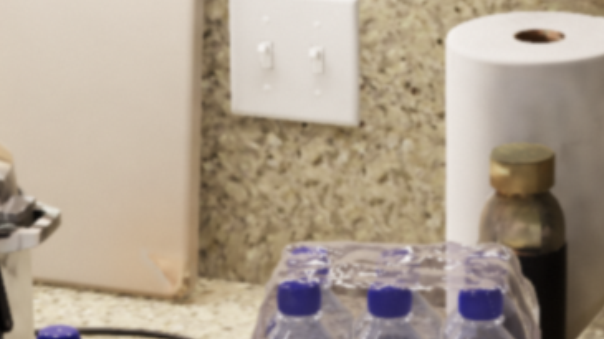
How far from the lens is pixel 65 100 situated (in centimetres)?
288.4

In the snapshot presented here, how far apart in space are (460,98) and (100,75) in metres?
0.394

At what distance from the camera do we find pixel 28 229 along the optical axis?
2.496 m

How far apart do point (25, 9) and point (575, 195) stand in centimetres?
55.2

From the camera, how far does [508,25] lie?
8.707 feet

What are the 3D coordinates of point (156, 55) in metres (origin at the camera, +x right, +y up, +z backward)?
(-0.122, 0.096, -2.844)

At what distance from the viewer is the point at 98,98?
287.2 cm

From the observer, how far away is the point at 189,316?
2853 millimetres

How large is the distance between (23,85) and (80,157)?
0.262ft

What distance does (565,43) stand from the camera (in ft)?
8.540

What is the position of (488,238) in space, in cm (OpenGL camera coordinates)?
(13.9, -5.2, -252.6)

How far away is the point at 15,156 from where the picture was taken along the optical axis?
114.67 inches

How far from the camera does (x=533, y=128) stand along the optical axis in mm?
2575

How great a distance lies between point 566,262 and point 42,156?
559mm

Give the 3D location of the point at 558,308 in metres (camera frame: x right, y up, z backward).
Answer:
(0.192, -0.104, -2.541)

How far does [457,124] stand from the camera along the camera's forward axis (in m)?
2.616
